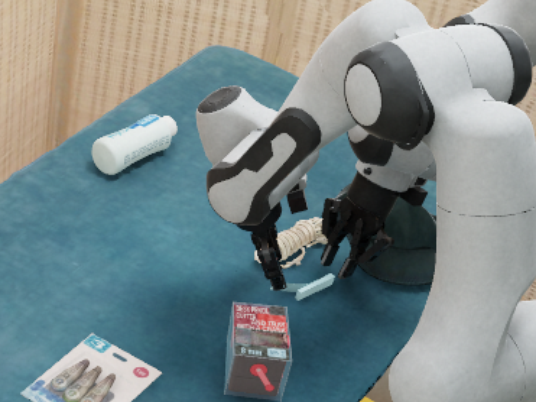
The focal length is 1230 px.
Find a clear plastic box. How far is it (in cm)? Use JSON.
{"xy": [249, 327], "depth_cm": 177.3}
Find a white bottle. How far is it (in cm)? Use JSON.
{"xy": [130, 142], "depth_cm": 214.6}
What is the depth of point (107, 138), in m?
2.133
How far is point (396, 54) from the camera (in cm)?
129.8
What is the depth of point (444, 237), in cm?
132.5
